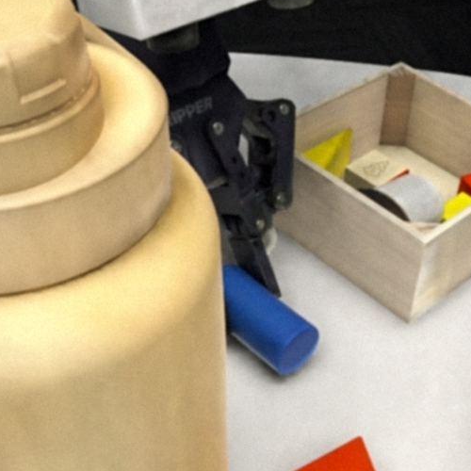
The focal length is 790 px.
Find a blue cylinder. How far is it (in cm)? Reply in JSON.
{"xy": [271, 327], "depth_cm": 38.9}
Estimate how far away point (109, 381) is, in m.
0.17
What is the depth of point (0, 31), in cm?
13.7
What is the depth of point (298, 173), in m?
0.45
